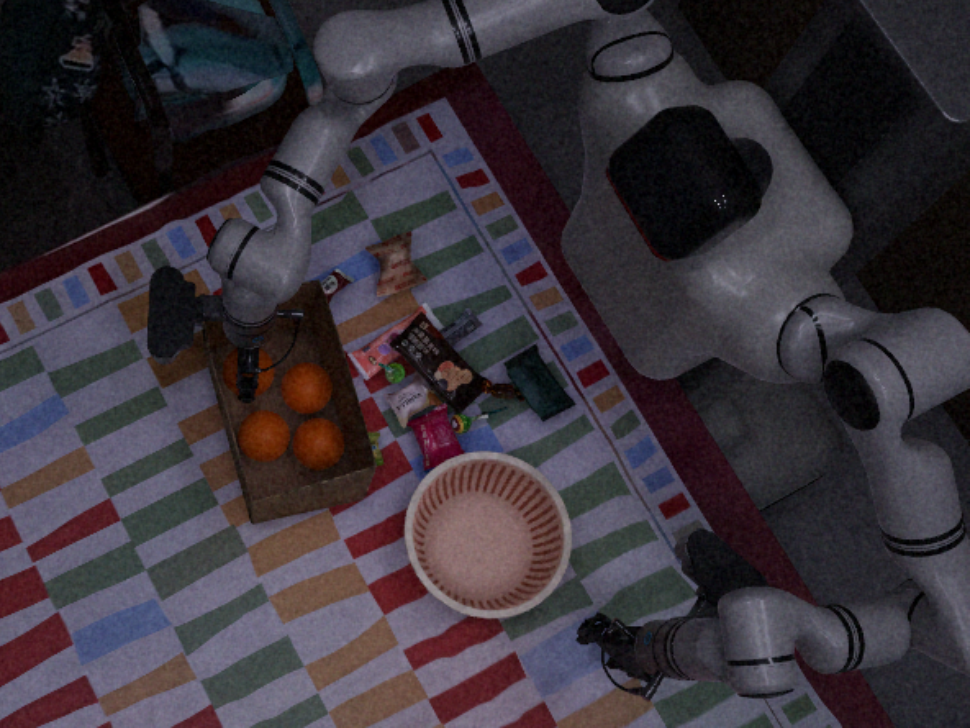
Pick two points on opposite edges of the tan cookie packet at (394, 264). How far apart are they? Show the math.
True size ≈ 6.5 cm
Edges: (386, 241), (403, 290)
Size in pixels = sqrt((403 - 386)^2 + (290 - 241)^2) = 52 px
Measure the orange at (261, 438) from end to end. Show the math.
True size ≈ 6.0 cm
Edges: (252, 458), (275, 413)
Size in pixels = sqrt((275 - 252)^2 + (458 - 413)^2) = 51 px
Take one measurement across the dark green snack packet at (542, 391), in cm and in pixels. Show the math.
True size ≈ 8.7 cm
Edges: (518, 354), (557, 413)
Size in pixels = sqrt((557 - 518)^2 + (413 - 354)^2) = 71 px
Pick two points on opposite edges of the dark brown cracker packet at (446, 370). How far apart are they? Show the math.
True size ≈ 12.1 cm
Edges: (406, 329), (474, 399)
Size in pixels = sqrt((474 - 406)^2 + (399 - 329)^2) = 98 px
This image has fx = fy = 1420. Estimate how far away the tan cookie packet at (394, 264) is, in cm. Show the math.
Distance = focal length * true size / size in pixels = 1420 * 6.5 / 52 = 177.5 cm
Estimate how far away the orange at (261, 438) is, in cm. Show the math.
Distance = focal length * true size / size in pixels = 1420 * 6.0 / 51 = 167.1 cm
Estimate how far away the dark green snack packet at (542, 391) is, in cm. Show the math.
Distance = focal length * true size / size in pixels = 1420 * 8.7 / 71 = 174.0 cm
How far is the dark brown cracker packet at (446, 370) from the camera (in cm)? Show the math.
Distance = focal length * true size / size in pixels = 1420 * 12.1 / 98 = 175.3 cm
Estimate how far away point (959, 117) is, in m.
1.173
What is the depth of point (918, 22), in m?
1.202
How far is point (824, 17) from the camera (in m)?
1.258
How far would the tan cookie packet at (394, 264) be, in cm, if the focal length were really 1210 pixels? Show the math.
Distance = focal length * true size / size in pixels = 1210 * 6.5 / 52 = 151.2 cm
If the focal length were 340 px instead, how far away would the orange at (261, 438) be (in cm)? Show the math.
Distance = focal length * true size / size in pixels = 340 * 6.0 / 51 = 40.0 cm
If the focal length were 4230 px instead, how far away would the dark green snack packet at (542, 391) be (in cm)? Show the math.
Distance = focal length * true size / size in pixels = 4230 * 8.7 / 71 = 518.3 cm
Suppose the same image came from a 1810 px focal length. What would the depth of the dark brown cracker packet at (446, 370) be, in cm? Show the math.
Distance = focal length * true size / size in pixels = 1810 * 12.1 / 98 = 223.5 cm
